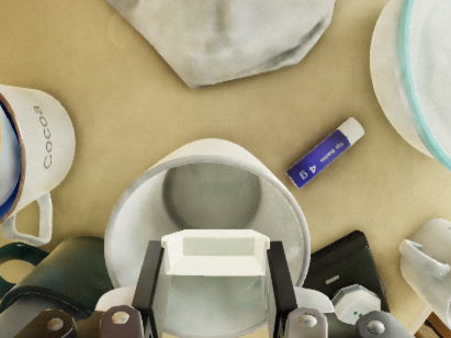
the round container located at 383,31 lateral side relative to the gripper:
right
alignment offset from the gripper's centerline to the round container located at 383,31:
right by 0.11 metres, up by 0.10 metres
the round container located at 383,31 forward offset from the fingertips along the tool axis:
0.09 metres
